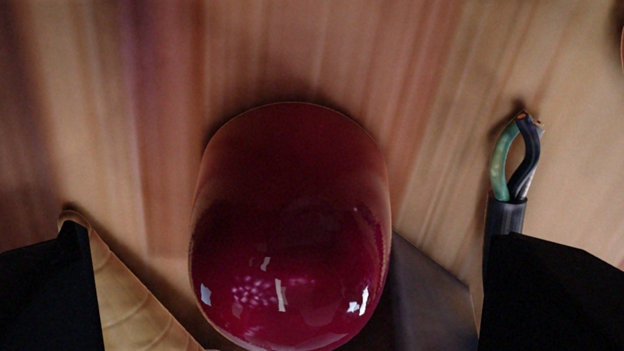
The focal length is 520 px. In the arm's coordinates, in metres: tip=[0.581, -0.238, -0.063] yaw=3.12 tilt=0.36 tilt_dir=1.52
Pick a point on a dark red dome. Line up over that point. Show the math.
Dark red dome: pixel (296, 279)
Where the gripper would land: (296, 251)
Gap right in the image ≈ 0.000 m
Gap up in the image ≈ -0.003 m
Image right, in the arm's axes = (cos(yaw), sin(yaw)) = (cos(3.12), sin(3.12)) = (-1.000, 0.022)
Image up, in the arm's axes = (-sin(yaw), cos(yaw)) = (-0.022, -1.000)
Move = gap right × image right + gap up × image up = 0.000 × (-1.000, 0.022) + (-0.003) × (-0.022, -1.000) = (0.000, 0.003) m
Goal = tip + move = (0.581, -0.238) + (0.000, 0.003) = (0.581, -0.235) m
Length of the move = √(0.000² + 0.003²) = 0.003 m
Lined up to begin with (within 0.02 m)? 0.003 < 0.02, so yes
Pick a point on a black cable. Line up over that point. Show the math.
Black cable: pixel (501, 208)
Where the gripper would land: (296, 251)
Gap right in the image ≈ 0.040 m
Gap up in the image ≈ -0.012 m, after correcting for the viewing angle (in raw pixels, the point is above the landing spot)
Image right, in the arm's axes = (cos(yaw), sin(yaw)) = (cos(3.12), sin(3.12)) = (-1.000, 0.022)
Image up, in the arm's axes = (-sin(yaw), cos(yaw)) = (-0.022, -1.000)
Move = gap right × image right + gap up × image up = 0.040 × (-1.000, 0.022) + (-0.012) × (-0.022, -1.000) = (-0.040, 0.013) m
Goal = tip + move = (0.581, -0.238) + (-0.040, 0.013) = (0.541, -0.225) m
Length of the move = √((-0.040)² + 0.013²) = 0.042 m
Lined up to begin with (within 0.02 m)? 0.042 ≥ 0.02, so no
